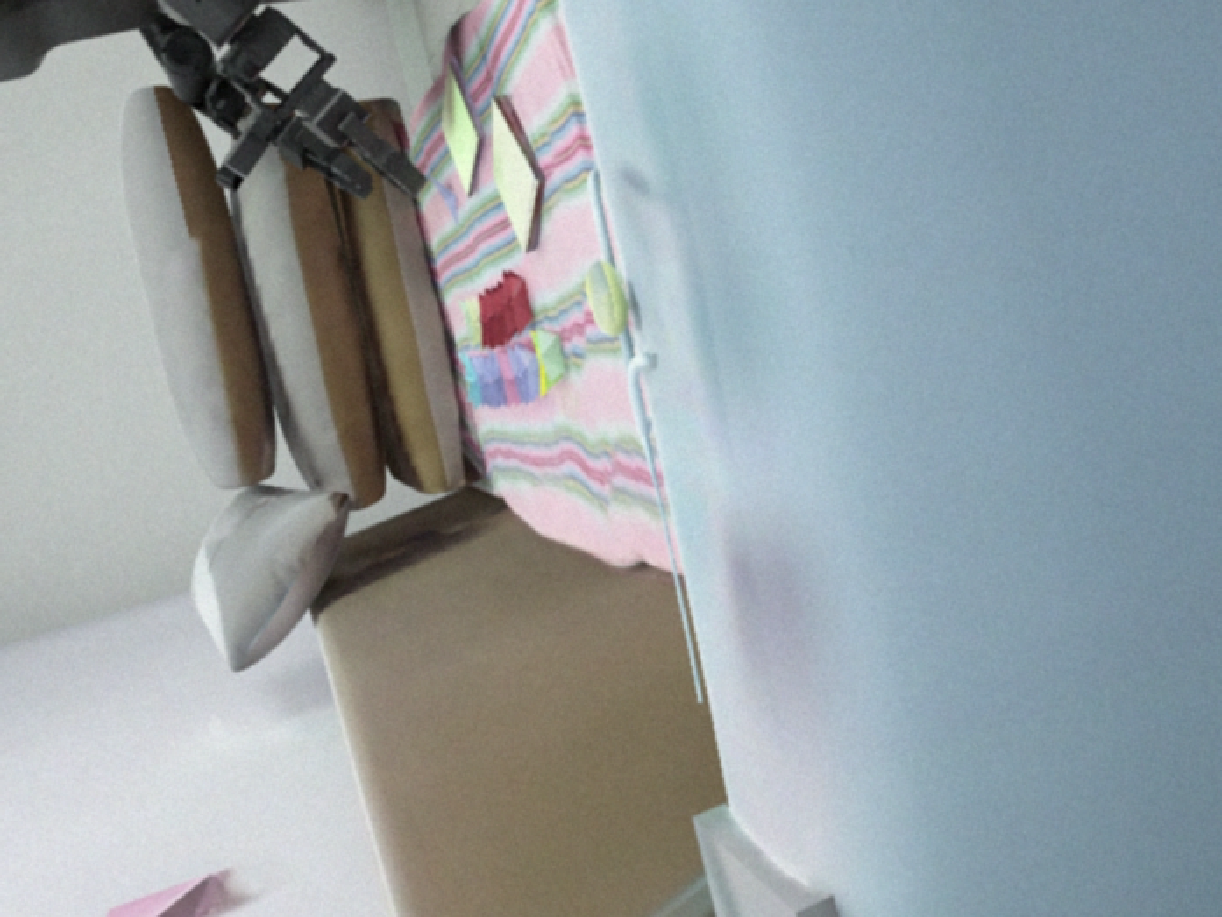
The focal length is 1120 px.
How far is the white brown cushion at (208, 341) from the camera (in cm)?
187.3
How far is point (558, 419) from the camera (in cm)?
148.5
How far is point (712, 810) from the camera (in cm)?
49.9
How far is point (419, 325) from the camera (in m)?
2.020
